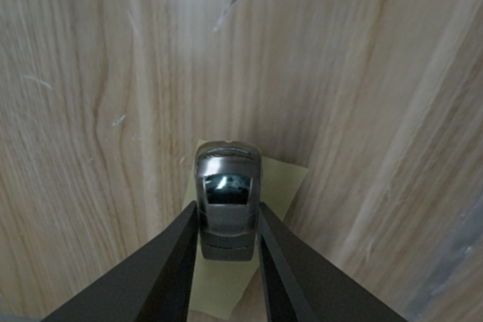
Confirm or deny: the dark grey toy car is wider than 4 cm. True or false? false
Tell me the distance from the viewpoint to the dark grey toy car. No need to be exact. 10 cm
